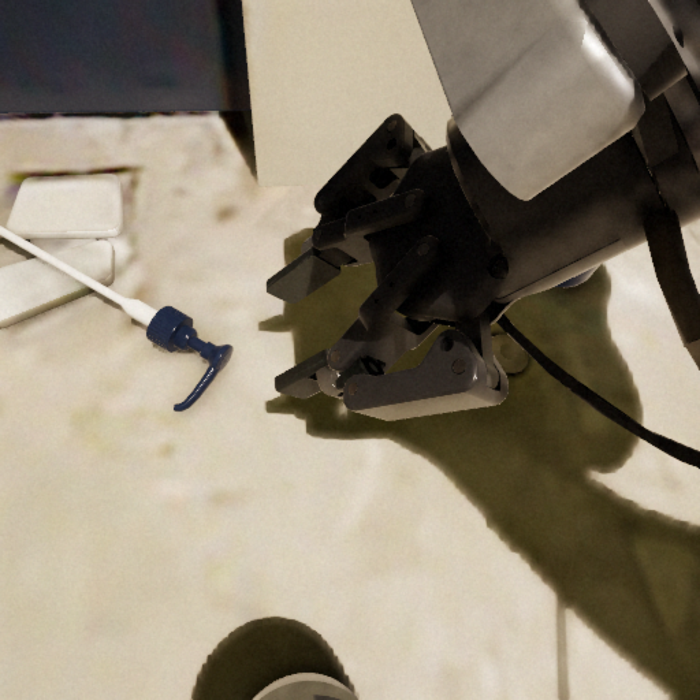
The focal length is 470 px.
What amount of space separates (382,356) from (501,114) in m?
0.131

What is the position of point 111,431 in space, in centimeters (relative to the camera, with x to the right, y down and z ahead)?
(-14.2, 4.8, 28.2)

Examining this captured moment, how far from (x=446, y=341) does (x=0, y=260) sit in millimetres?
328

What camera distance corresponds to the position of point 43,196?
348mm

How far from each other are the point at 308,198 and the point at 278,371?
0.161 metres

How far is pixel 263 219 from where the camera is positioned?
14.79 inches

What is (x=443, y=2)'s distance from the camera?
9.8cm

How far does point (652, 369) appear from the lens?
345 millimetres

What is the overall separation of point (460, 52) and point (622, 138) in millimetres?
67

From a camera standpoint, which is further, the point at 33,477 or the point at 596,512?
the point at 596,512

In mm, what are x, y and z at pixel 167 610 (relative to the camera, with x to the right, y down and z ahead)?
(-93, 132, 241)

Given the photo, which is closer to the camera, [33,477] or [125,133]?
[33,477]

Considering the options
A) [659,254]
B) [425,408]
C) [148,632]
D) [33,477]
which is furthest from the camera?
[33,477]

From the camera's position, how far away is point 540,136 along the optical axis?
0.272 feet

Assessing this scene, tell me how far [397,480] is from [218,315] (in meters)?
0.164

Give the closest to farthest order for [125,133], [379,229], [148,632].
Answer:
[379,229], [148,632], [125,133]

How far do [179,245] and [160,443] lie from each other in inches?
6.04

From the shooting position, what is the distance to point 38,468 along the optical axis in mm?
268

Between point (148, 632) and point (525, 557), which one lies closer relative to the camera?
point (148, 632)

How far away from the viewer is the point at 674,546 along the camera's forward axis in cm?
28.4

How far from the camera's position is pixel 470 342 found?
6.59 inches

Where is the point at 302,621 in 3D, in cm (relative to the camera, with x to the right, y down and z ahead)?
(-2.4, 14.0, 24.5)

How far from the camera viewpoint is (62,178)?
1.175 feet
